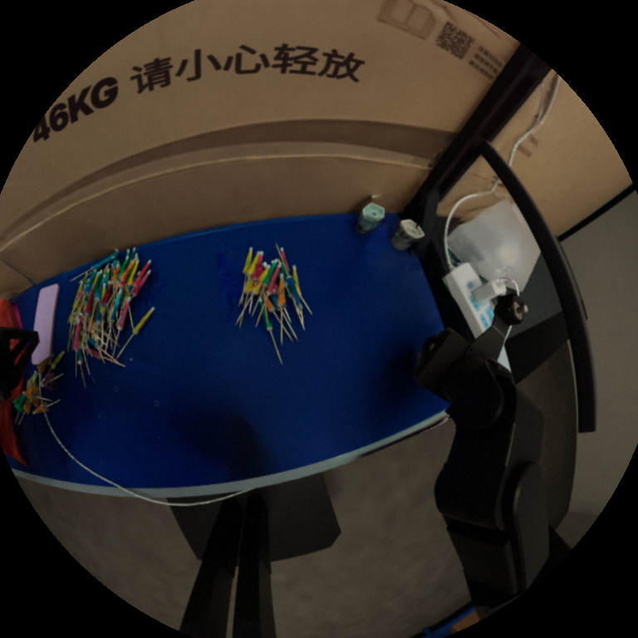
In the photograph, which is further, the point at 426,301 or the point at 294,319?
the point at 426,301

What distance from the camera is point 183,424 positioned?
10.37 inches

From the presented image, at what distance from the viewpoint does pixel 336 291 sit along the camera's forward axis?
36.6 centimetres

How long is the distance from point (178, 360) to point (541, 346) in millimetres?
860

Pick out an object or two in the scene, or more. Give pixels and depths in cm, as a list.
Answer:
- white cable (511, 156): 25.4 cm

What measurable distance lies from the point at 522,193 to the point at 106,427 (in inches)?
26.09

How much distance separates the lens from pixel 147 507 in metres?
0.68

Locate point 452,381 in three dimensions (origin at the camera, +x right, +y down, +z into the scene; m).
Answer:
(0.128, 0.060, 0.196)

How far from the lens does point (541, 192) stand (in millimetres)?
406

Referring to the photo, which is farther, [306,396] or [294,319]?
[294,319]

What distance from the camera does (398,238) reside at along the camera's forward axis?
398 mm

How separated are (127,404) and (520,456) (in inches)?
17.39

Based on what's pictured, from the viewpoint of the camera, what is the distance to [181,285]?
317mm

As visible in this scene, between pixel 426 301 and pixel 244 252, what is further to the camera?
pixel 426 301

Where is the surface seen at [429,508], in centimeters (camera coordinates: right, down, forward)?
(64.0, 110.4, 95.2)

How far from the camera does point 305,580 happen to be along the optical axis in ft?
2.31

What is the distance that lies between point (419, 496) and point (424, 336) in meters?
1.19

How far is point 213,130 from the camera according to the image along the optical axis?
7.55 inches
